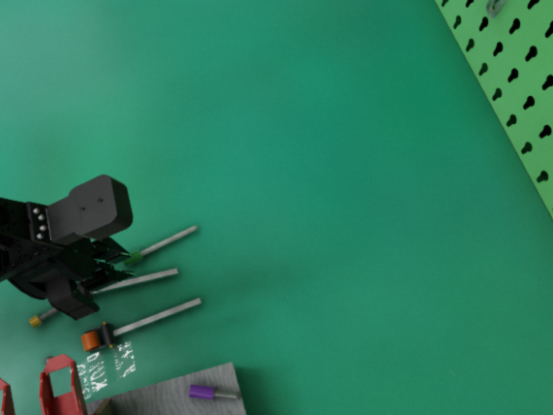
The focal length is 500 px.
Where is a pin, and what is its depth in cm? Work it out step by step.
Pixel: (198, 390)
Edge pixels: (189, 390), (238, 395)
Size in pixels = √((238 − 189)² + (395 − 390)²) = 49 px
Actual size ≈ 5.7 cm
Distance from the camera = focal length × actual size ÷ size in pixels = 500 × 5.7 ÷ 49 = 58.2 cm
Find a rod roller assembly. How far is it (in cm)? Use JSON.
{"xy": [107, 329], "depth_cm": 68.7}
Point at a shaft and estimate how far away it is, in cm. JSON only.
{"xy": [138, 256], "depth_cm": 72.8}
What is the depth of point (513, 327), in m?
0.688
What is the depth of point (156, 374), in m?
0.682
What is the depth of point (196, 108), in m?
0.831
